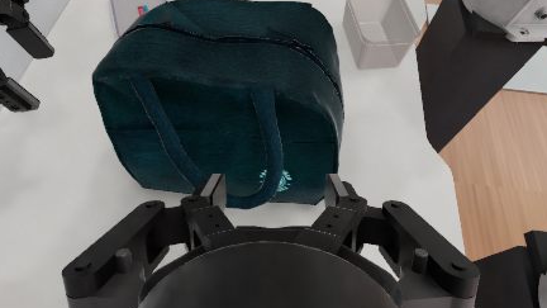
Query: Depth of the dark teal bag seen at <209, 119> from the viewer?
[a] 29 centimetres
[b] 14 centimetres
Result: [a]
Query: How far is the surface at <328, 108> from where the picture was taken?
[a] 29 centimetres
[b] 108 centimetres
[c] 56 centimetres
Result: [a]
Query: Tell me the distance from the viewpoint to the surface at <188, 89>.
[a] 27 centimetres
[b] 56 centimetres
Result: [a]
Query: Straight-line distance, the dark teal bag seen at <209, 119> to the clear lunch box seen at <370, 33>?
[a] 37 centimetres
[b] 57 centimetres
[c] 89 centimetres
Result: [a]
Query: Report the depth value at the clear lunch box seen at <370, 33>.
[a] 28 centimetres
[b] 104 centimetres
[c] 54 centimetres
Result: [c]
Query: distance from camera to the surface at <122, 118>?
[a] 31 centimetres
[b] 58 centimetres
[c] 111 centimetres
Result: [a]
